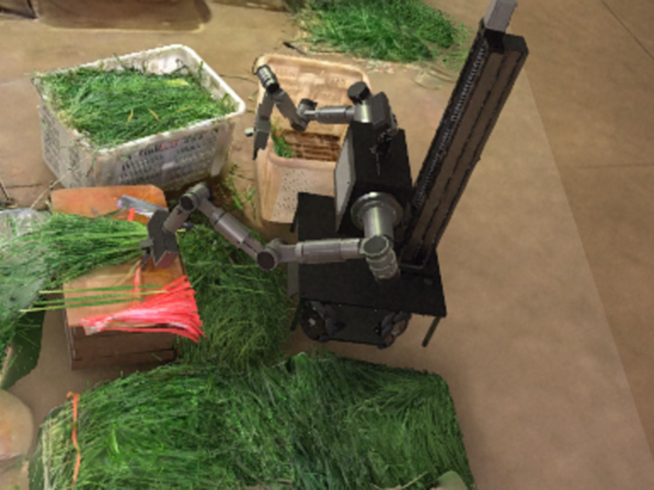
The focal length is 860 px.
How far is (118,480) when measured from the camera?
2.329 m

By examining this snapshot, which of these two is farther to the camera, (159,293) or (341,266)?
(341,266)

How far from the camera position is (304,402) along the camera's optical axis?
8.642 ft

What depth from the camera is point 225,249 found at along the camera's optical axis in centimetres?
306.1

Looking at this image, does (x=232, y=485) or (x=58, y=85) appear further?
(x=58, y=85)

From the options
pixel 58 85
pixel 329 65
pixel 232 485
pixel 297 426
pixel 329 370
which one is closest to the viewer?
pixel 232 485

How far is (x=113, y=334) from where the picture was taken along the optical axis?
2.663 m

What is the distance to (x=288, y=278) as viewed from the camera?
3.021 meters

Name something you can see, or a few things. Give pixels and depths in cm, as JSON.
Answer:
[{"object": "white plastic crate", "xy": [177, 181], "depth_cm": 342.1}, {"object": "red plastic ties", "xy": [167, 320], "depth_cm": 257.2}]

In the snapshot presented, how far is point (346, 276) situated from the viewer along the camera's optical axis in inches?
111.65

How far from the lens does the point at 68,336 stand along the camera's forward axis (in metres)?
2.753

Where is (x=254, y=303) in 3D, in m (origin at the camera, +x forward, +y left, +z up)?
(2.963, 0.250, -0.203)

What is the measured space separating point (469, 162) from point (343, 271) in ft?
1.840

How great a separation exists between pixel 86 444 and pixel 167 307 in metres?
0.465

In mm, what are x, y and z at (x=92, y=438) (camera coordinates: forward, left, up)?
(2398, 652, -538)

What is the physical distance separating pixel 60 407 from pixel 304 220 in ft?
3.295

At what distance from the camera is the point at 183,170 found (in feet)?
10.849

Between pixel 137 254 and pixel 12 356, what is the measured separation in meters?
0.486
